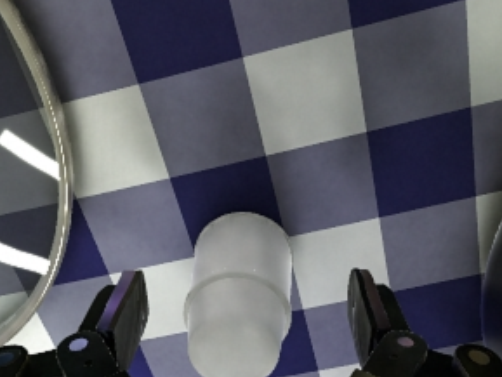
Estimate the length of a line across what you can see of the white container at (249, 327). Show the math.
True span ≈ 3.8 cm
Edge pixels: (186, 298), (289, 301)
Apparent span = √((289 − 186)² + (301 − 298)²) = 103 px
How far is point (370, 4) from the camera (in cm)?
17.2
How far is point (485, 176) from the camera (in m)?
0.199
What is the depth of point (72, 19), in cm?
17.5
